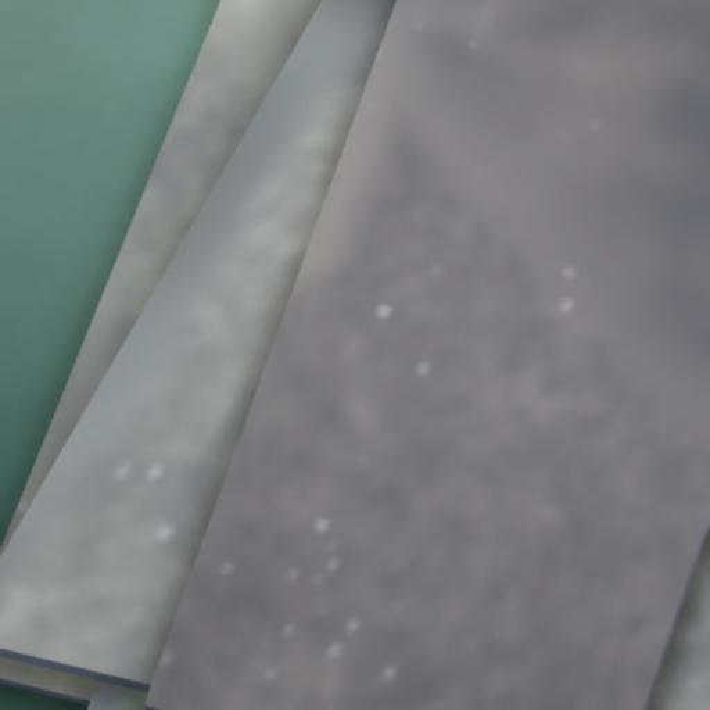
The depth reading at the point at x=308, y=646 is 77.6 cm.
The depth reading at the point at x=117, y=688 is 79.3 cm.
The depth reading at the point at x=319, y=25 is 89.6 cm.
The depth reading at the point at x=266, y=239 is 85.6 cm.
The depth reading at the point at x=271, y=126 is 87.8 cm.
